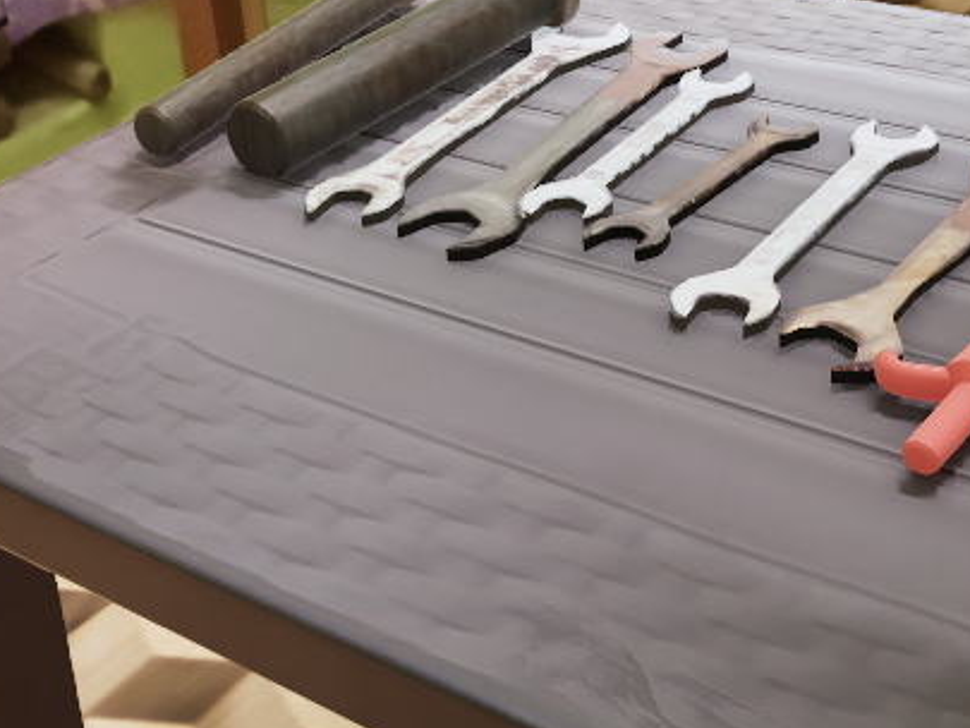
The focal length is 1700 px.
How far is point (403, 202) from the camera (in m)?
0.57
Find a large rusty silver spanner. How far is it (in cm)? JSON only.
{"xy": [477, 116], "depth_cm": 62.8}
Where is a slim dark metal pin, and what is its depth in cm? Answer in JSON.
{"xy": [267, 68], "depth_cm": 66.1}
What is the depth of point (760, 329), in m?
0.48
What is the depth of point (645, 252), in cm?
52.9
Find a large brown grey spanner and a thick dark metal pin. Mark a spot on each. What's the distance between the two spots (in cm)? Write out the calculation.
Large brown grey spanner: at (614, 104), depth ~ 62.9 cm
Thick dark metal pin: at (360, 92), depth ~ 61.3 cm
Offset across the image ~ 9.3 cm
Depth offset = 62.9 - 61.3 = 1.6 cm
Total distance = sqrt(offset across the image**2 + depth offset**2) = sqrt(9.3**2 + 1.6**2) = 9.4 cm
